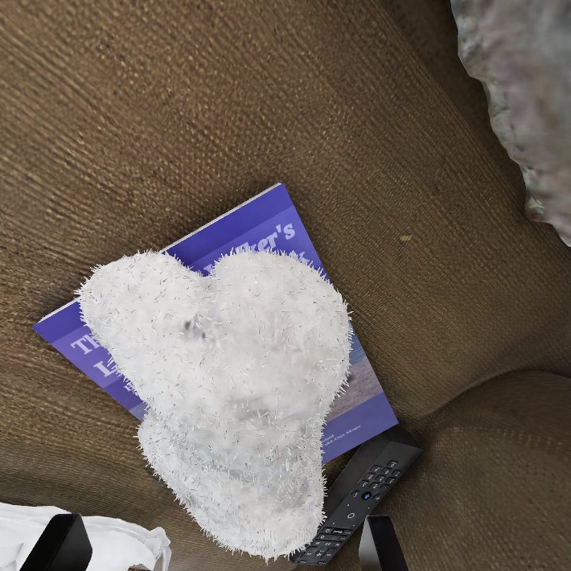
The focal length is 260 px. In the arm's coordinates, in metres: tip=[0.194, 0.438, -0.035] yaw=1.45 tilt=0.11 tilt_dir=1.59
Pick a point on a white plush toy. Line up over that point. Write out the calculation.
White plush toy: at (244, 476)
Where the gripper would land: (229, 468)
Gap right in the picture ≈ 0.006 m
Gap up in the picture ≈ -0.012 m
Picture right, in the arm's axes = (cos(yaw), sin(yaw)) = (cos(1.45), sin(1.45)) = (0.121, 0.993)
Picture up, in the arm's axes = (-sin(yaw), cos(yaw)) = (-0.993, 0.121)
Move = gap right × picture right + gap up × picture up = 0.006 × (0.121, 0.993) + (-0.012) × (-0.993, 0.121) = (0.013, 0.005) m
Target = tip + move = (0.194, 0.438) + (0.013, 0.005) = (0.207, 0.443) m
Length of the move = √(0.013² + 0.005²) = 0.014 m
Lined up before moving (within 0.02 m)? 0.014 < 0.02, so yes
